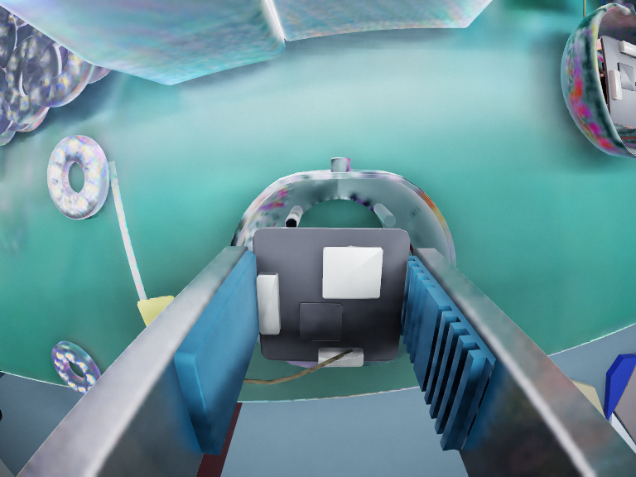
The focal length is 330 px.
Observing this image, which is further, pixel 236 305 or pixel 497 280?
pixel 497 280

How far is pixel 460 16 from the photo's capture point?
92mm

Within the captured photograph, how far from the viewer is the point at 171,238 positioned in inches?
5.39

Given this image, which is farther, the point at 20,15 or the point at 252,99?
the point at 252,99

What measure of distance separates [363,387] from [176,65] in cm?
16.5

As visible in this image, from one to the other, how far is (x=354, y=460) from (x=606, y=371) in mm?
1341

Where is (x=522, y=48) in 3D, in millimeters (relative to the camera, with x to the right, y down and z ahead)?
(91, -85, 110)

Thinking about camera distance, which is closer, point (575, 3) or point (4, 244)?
point (575, 3)

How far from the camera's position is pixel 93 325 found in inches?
5.98

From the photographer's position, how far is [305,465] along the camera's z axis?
1.243 meters

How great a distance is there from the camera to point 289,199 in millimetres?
121

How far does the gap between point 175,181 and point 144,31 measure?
0.251 ft

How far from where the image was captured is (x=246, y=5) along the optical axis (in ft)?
0.202

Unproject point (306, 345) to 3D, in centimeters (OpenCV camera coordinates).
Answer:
(-0.3, 2.9, 8.6)

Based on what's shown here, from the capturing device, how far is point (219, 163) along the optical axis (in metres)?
0.128

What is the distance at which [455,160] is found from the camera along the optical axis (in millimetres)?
125

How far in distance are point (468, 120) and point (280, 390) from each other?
156 millimetres
